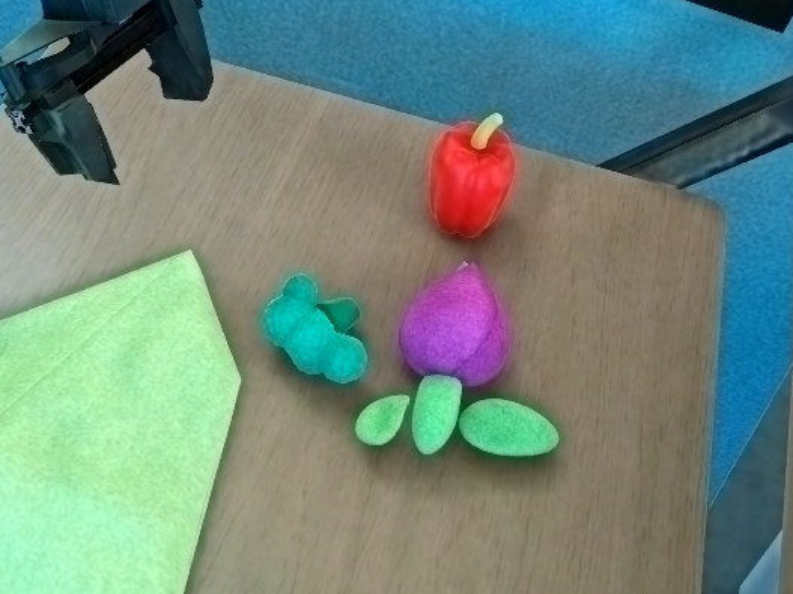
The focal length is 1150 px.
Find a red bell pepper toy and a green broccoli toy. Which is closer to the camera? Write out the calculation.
Red bell pepper toy: at (479, 151), depth: about 63.8 cm
Green broccoli toy: at (304, 334), depth: about 54.9 cm
Compare the depths: 54.9 < 63.8
Closer to the camera: green broccoli toy
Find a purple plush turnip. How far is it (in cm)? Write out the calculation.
Position in the image: (452, 357)
Endpoints: (402, 322), (482, 383)
Size in the image = sqrt((482 - 402)^2 + (383 - 322)^2) = 101 px
Real size: about 4.9 cm
Distance = focal length * real size / size in the image = 1150 * 4.9 / 101 = 55.8 cm
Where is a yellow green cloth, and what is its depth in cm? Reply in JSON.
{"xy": [35, 534], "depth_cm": 46.6}
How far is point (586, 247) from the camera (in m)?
0.66
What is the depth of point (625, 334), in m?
0.62
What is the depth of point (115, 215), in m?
0.63
